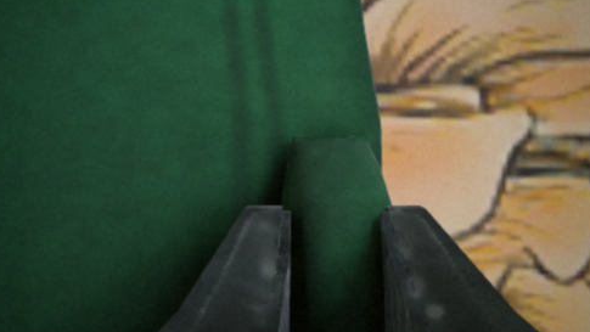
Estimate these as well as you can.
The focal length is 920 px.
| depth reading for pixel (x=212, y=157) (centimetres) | 11.0 |
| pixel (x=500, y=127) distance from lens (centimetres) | 32.2 |
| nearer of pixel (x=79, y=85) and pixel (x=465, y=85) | pixel (x=79, y=85) |
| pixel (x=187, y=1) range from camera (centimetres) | 11.0 |
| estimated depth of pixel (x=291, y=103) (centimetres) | 11.4 |
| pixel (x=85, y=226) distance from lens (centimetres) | 10.4 |
